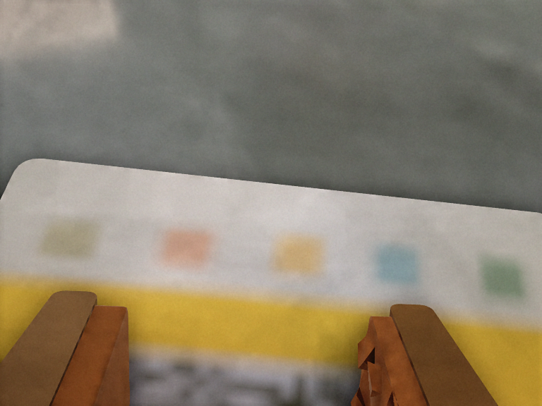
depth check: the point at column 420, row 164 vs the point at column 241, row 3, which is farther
The point at column 241, row 3.
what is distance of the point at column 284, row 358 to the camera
74 mm.
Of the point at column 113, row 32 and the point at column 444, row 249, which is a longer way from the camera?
The point at column 113, row 32.
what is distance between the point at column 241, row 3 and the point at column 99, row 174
53 mm.
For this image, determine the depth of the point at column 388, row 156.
101 mm.
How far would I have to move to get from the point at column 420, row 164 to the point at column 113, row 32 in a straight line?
60 mm.
